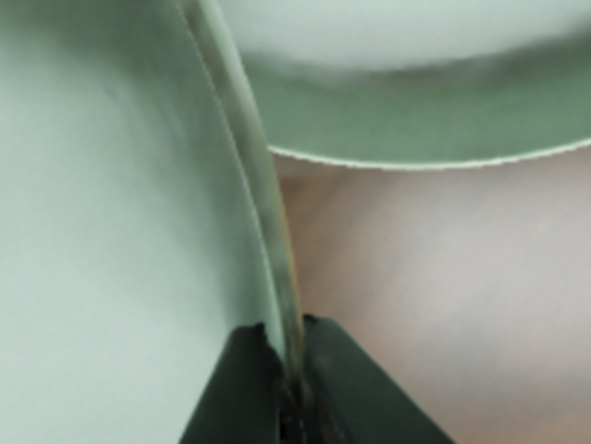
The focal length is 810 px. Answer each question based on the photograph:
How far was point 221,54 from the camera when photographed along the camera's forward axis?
53mm

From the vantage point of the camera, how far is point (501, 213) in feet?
0.565

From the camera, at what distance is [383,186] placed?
0.574 feet

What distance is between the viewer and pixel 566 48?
0.148 m

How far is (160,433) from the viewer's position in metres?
0.100

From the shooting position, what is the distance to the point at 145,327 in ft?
0.302

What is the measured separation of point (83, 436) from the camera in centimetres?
10.5

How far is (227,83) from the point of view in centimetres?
5.3

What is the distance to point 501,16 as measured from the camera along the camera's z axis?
149 millimetres
